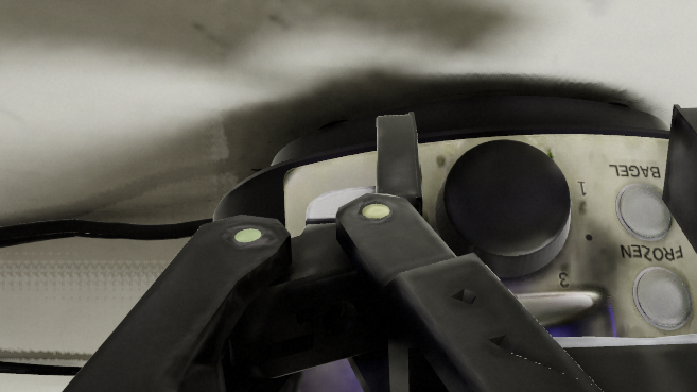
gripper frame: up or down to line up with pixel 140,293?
In gripper coordinates, pointing straight at pixel 140,293 requires the gripper to move down.
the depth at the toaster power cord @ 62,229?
The toaster power cord @ 62,229 sits 10.4 inches from the camera.
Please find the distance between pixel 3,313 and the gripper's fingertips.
Distance from the fingertips to pixel 3,313: 11.1 inches.
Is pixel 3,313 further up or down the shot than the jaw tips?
In the shot, pixel 3,313 appears further down.
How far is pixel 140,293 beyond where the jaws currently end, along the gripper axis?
Along the tool axis, pixel 140,293 sits beyond the tool tip by 5.3 inches.
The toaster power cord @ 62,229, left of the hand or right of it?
In this image, the toaster power cord @ 62,229 sits on the gripper's left.
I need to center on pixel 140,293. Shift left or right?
The side of the gripper that pixel 140,293 is on is the left.
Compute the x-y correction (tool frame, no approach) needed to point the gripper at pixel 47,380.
The end effector points straight at pixel 47,380 after shifting 9.0 inches to the left and 9.8 inches down.
